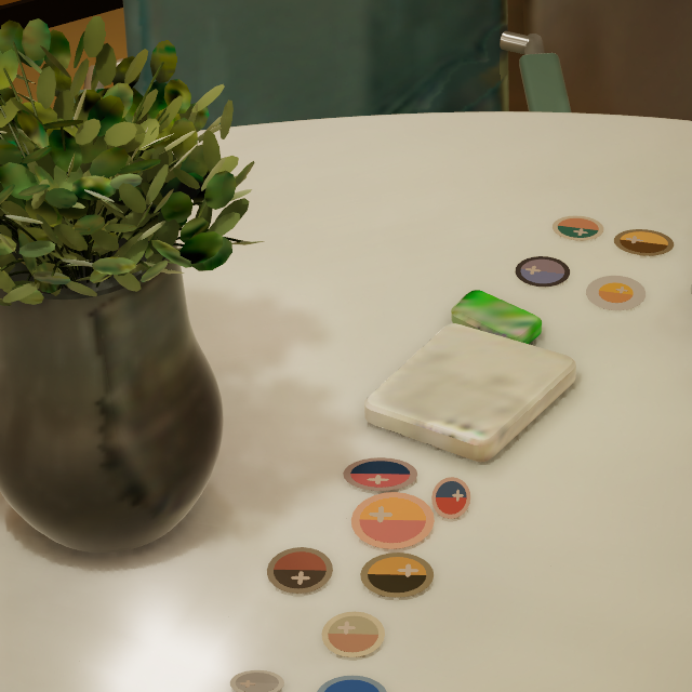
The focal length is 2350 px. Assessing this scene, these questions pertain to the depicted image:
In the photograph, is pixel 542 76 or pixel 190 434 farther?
pixel 542 76

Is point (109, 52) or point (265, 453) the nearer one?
point (109, 52)

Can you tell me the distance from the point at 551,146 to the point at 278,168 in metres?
0.28

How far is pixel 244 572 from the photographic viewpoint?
6.316 ft

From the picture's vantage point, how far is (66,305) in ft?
5.83

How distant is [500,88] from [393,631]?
1119 mm

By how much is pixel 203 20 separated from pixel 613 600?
1133 mm

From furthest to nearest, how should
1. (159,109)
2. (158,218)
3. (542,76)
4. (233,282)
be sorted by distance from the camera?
(542,76) → (233,282) → (159,109) → (158,218)

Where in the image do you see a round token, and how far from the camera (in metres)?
[560,273], 2.226 metres

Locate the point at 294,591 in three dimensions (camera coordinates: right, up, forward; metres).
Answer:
(-0.042, -0.199, 1.901)

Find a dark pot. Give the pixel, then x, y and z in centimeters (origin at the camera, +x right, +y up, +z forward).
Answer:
(114, 401), at (-18.1, -4.4, 183.4)

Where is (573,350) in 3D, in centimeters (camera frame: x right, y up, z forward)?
(20.7, -0.4, 213.5)

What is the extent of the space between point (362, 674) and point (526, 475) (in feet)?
0.88

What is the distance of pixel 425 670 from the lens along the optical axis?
1831 mm

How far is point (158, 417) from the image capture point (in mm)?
1859

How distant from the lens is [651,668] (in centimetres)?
182.4

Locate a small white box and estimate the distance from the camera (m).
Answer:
(515, 383), 2.065 m

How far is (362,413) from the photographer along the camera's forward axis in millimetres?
2077

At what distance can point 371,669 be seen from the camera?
1.83 meters

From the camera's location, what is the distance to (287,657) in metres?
1.85
